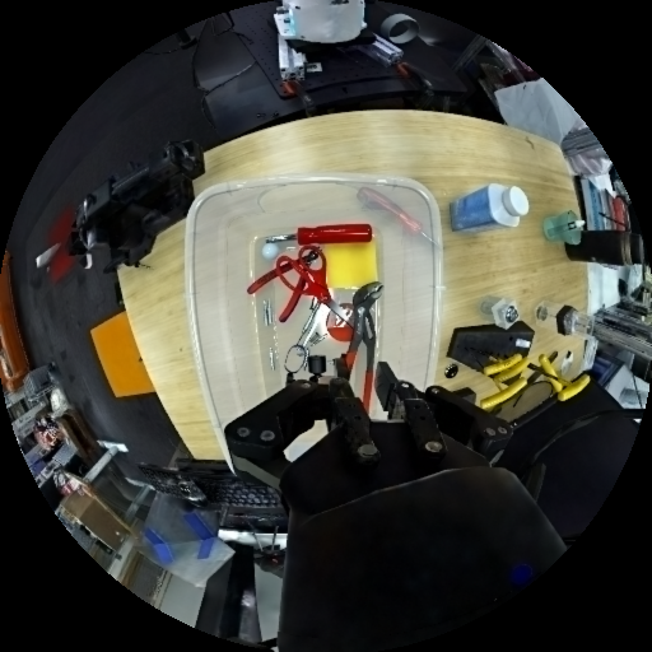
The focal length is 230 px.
[INFO] the black bottle near (x=569, y=251) distance to camera: 31cm
[INFO] the point at (x=464, y=293) distance to camera: 35cm
[INFO] the point at (x=578, y=276) distance to camera: 34cm
[INFO] the point at (x=358, y=338) distance to camera: 34cm
[INFO] the yellow sticky notes near (x=348, y=273) distance to camera: 33cm
